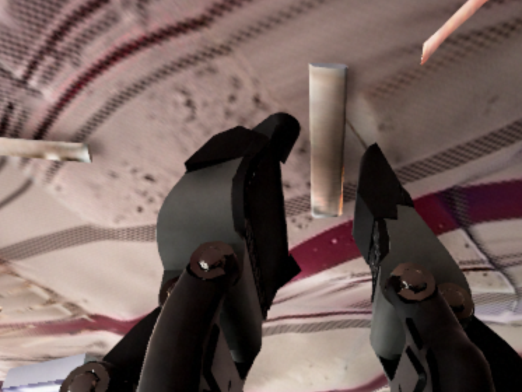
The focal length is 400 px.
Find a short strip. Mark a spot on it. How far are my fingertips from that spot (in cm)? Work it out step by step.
Where the fingertips would meet: pixel (326, 164), depth: about 13.3 cm
Short strip: pixel (323, 160), depth: about 13.5 cm
Ahead = object depth - fingertip depth = 13.5 - 13.3 = 0.2 cm
Right of the fingertips: about -0.1 cm
Down from the fingertips: about -0.1 cm
Total distance = sqrt(ahead^2 + right^2 + down^2) = sqrt(0.2^2 + (-0.1)^2 + (-0.1)^2) = 0.2 cm
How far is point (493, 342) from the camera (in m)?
0.085
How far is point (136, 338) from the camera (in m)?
0.088
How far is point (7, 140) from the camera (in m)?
0.138
